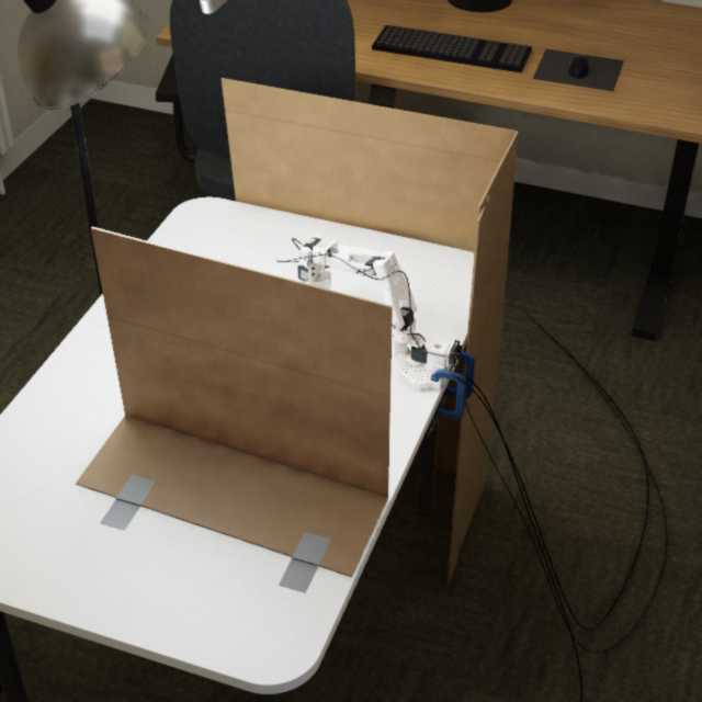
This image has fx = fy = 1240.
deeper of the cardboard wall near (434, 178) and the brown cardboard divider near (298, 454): the cardboard wall
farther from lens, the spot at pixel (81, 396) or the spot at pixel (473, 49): the spot at pixel (473, 49)
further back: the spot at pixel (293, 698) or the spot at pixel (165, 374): the spot at pixel (293, 698)
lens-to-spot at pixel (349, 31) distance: 3.04 metres
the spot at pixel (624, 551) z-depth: 3.06 metres
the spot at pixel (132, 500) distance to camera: 2.17 metres
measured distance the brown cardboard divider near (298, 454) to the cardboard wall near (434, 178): 0.76 metres
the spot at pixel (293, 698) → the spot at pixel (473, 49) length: 1.82 metres
